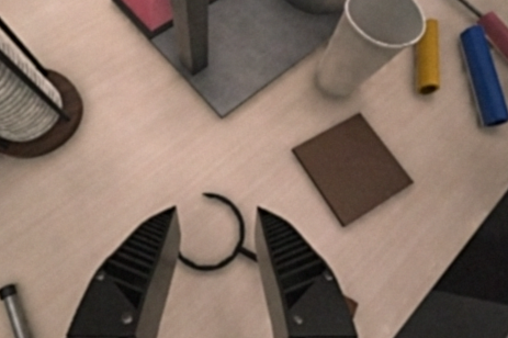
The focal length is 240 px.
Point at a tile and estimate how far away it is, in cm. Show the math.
Location: (340, 162)
Edges: (328, 129), (378, 205)
Size in the image = sqrt((378 - 328)^2 + (205 - 129)^2) = 91 px
Physical size ≈ 9.9 cm
Depth = focal length * physical size / size in the image = 240 * 9.9 / 91 = 26.1 cm
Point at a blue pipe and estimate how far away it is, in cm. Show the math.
Location: (489, 79)
Edges: (470, 26), (497, 126)
Size in the image = sqrt((497 - 470)^2 + (126 - 26)^2) = 104 px
Physical size ≈ 14.1 cm
Depth = focal length * physical size / size in the image = 240 * 14.1 / 104 = 32.5 cm
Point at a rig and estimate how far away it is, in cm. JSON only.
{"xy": [240, 32], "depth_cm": 31.1}
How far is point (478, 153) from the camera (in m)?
0.29
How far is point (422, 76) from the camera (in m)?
0.30
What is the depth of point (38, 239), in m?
0.23
